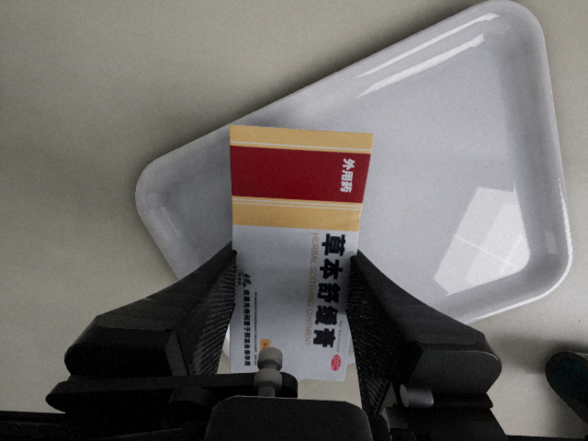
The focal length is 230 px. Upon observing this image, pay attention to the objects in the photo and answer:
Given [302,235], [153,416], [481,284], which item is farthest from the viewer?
[481,284]

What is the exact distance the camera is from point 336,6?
0.14 metres

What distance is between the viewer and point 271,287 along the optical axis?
11.1 cm

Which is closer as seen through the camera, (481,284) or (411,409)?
(411,409)

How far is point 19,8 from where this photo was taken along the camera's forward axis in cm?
13.8

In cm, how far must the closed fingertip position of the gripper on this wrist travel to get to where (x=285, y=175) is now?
4.7

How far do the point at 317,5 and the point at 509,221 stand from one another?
189 millimetres

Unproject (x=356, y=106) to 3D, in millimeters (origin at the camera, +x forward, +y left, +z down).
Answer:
(145, -38, -71)

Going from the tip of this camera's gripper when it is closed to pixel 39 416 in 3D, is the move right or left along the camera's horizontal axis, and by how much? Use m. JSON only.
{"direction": "left", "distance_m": 0.063}

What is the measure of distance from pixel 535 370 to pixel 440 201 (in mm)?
183

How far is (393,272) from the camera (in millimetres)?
175

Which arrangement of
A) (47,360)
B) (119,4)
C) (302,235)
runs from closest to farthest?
1. (302,235)
2. (119,4)
3. (47,360)

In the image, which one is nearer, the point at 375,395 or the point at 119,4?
the point at 375,395

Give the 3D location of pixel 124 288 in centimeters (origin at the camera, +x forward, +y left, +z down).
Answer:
(18.4, 13.3, 5.3)

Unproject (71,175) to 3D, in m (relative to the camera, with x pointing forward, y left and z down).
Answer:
(0.162, 0.154, -0.031)

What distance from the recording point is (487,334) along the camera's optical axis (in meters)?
0.19

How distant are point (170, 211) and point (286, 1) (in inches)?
5.83

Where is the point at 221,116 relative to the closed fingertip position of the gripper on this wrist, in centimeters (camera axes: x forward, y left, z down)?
(2.7, 4.6, -8.8)

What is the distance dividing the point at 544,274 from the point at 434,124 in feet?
0.45

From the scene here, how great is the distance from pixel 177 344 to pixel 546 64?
218 millimetres

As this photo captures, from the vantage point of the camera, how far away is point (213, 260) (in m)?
0.10

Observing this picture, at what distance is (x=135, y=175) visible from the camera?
162 millimetres

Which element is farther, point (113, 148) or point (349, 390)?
point (349, 390)

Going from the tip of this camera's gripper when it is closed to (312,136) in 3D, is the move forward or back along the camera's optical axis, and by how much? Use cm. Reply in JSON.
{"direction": "back", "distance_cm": 2.7}

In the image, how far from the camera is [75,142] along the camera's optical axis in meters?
0.16

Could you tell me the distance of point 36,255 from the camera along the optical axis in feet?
0.58

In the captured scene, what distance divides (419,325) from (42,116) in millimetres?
237
